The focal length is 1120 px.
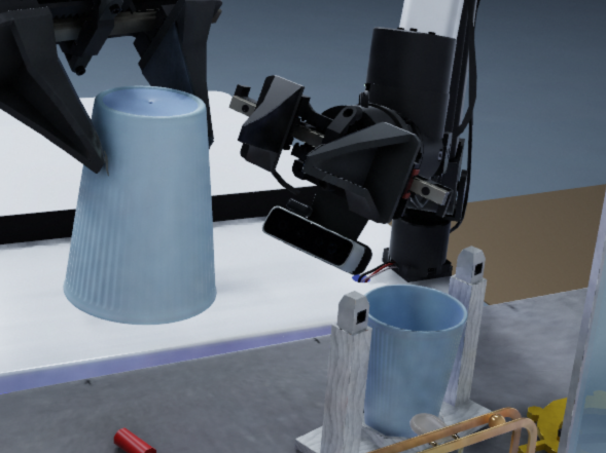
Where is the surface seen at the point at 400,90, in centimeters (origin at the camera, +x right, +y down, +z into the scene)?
(6.8, -9.5, 78.2)

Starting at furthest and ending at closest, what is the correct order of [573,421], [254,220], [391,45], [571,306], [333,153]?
1. [254,220]
2. [571,306]
3. [391,45]
4. [573,421]
5. [333,153]

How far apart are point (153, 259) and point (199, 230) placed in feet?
0.094

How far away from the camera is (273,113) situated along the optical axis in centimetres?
69.1

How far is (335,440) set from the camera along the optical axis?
0.835 meters

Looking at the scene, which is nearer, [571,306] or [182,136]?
[182,136]

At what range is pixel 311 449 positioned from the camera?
2.816ft

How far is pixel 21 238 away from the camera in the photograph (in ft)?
3.860

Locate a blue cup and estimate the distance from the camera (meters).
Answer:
[119,216], 0.552 meters

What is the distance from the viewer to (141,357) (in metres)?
0.998

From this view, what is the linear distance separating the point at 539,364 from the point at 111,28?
593 millimetres

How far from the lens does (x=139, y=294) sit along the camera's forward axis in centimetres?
56.2

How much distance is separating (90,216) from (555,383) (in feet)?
1.853

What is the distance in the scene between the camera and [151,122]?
0.539m

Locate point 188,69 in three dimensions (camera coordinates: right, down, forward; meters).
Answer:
(-0.061, -0.084, 0.593)

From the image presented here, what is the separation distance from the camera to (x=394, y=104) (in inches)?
30.88

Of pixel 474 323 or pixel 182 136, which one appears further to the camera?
pixel 474 323

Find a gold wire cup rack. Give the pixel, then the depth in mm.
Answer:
[428,424], 655 mm

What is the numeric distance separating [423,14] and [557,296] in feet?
1.326
